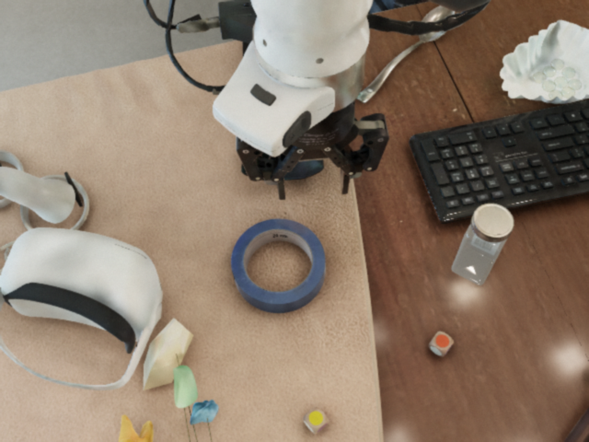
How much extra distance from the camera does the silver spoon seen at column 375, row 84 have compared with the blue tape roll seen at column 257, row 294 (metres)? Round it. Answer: 0.18
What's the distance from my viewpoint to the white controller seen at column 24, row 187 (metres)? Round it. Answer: 0.76
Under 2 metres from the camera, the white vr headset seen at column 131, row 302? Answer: Yes.
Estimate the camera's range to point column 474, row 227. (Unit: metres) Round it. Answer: 0.72
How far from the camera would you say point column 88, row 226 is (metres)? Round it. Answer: 0.85
